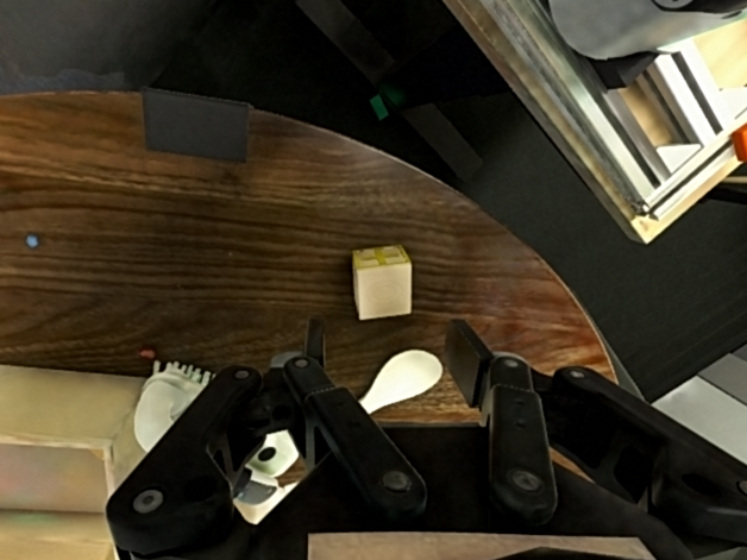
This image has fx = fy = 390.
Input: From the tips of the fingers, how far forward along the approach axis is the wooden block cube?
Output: 4.2 cm
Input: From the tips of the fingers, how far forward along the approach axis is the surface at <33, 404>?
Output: 2.6 cm
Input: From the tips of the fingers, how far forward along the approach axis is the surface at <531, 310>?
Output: 7.9 cm
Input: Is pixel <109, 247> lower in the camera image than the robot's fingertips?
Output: no
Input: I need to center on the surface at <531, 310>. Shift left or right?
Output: right
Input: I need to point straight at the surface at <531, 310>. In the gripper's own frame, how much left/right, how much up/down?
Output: right 11.2 cm, down 2.4 cm
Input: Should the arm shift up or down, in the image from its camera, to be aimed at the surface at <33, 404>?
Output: down
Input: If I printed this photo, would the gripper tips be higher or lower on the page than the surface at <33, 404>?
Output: higher
